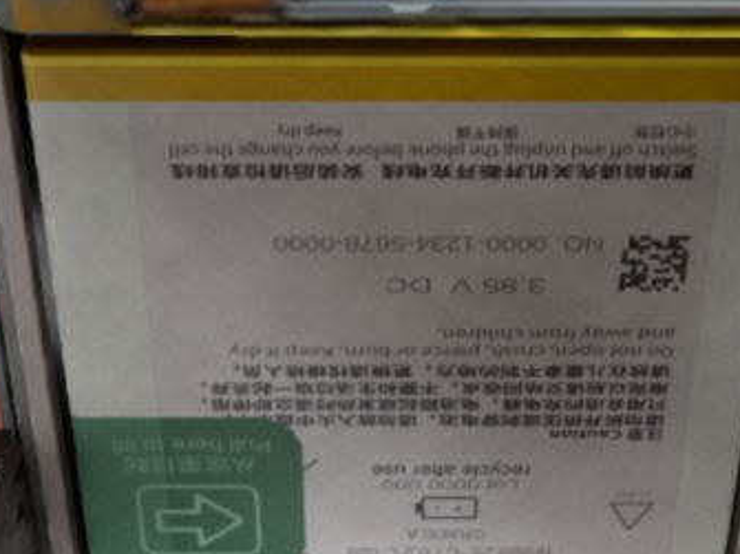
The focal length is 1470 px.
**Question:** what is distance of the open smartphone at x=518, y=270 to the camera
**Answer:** Approximately 13.1 cm

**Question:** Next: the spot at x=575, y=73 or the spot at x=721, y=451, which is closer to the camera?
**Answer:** The spot at x=575, y=73

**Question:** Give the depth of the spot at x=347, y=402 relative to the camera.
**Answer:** Approximately 13.9 cm

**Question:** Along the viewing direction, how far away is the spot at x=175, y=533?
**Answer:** Approximately 14.8 cm

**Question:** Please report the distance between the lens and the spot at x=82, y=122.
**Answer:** Approximately 12.3 cm

